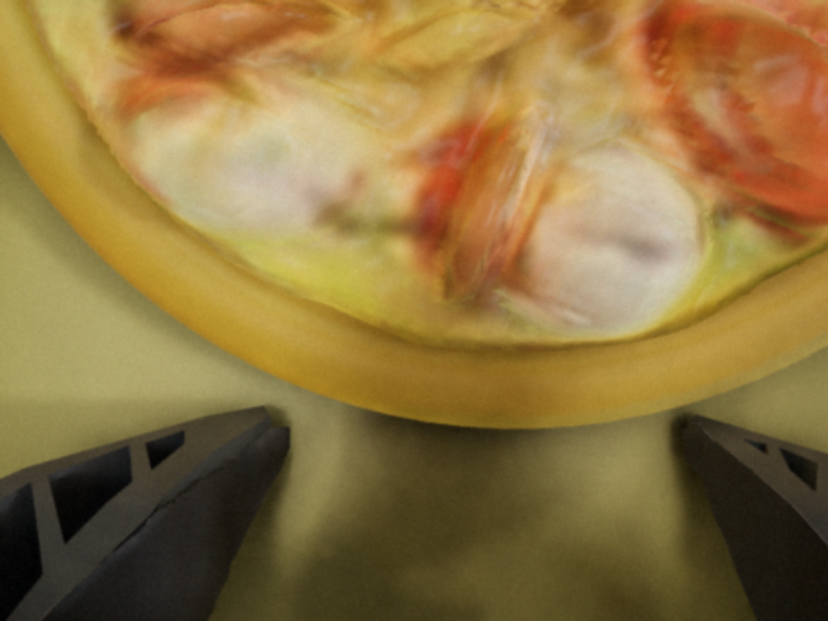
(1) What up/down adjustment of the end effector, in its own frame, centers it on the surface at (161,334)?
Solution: up by 0.013 m
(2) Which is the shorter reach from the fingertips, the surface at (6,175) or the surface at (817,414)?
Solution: the surface at (817,414)
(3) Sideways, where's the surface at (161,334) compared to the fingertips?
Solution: left by 0.054 m
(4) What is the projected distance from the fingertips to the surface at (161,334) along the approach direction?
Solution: 0.009 m
